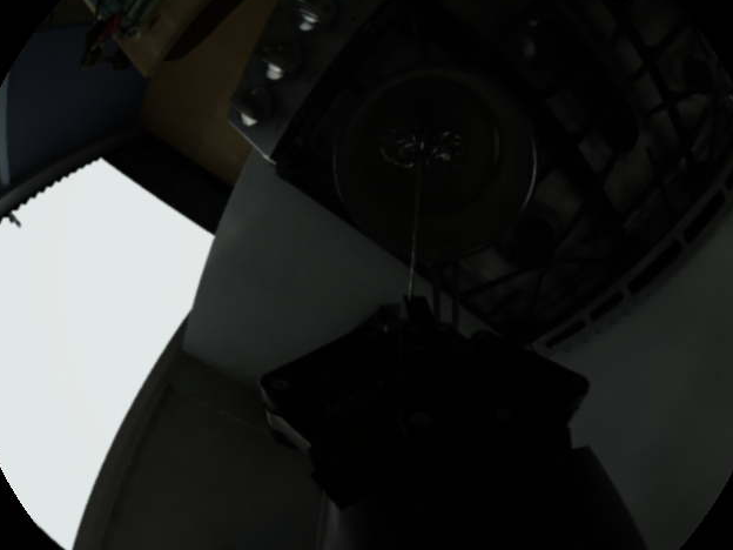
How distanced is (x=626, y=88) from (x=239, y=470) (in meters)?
1.18

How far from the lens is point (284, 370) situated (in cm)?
9.0

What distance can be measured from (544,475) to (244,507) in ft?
2.83

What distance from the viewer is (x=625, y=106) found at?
0.23 metres

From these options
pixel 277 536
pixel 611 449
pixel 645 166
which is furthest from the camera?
pixel 277 536

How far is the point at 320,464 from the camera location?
0.06 m

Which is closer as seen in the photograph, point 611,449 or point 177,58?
point 611,449

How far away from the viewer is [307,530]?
0.58m

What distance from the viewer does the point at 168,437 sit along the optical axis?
0.54 m

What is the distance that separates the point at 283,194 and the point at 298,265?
12.6cm

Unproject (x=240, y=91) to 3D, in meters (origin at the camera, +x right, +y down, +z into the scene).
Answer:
(-0.170, -0.248, 0.303)

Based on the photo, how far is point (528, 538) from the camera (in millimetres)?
22

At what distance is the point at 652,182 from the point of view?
0.25 meters

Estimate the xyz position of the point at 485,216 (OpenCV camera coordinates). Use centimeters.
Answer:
(11.9, -5.8, 26.5)

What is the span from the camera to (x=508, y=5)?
0.21 meters

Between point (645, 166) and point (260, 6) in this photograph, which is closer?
point (645, 166)

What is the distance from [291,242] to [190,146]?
128.7 centimetres

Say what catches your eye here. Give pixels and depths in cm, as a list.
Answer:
- range knob (253,104): 28.1 cm
- whisk (404,148): 14.8 cm
